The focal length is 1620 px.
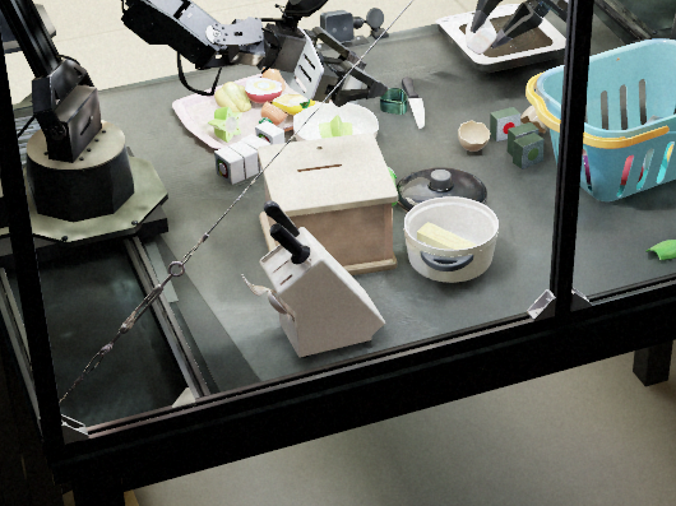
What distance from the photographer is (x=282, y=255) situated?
71.73 inches

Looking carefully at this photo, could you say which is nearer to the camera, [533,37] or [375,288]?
[375,288]

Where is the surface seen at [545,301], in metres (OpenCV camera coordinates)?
(0.242, 0.057, 1.882)

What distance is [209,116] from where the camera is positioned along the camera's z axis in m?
2.296

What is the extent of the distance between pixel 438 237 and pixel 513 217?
146 millimetres

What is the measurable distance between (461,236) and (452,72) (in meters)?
0.433

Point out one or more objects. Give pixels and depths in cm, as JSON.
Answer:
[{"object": "knife block", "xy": [320, 316], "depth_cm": 182.6}, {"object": "half egg shell", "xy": [467, 131], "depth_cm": 221.6}]

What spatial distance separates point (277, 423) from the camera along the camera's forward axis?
180.4cm

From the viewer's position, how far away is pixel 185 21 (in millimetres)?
1861

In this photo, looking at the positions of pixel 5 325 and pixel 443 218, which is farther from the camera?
pixel 443 218

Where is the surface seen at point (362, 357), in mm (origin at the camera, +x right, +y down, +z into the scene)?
(28, 118, 1827)

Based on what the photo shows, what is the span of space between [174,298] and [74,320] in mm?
121

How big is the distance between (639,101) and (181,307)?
2.533 feet

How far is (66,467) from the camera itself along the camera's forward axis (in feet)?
5.669

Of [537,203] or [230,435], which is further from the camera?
[537,203]

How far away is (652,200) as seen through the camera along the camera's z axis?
6.891 ft

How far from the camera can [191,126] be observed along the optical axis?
2260 millimetres

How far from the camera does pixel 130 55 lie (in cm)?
402.8
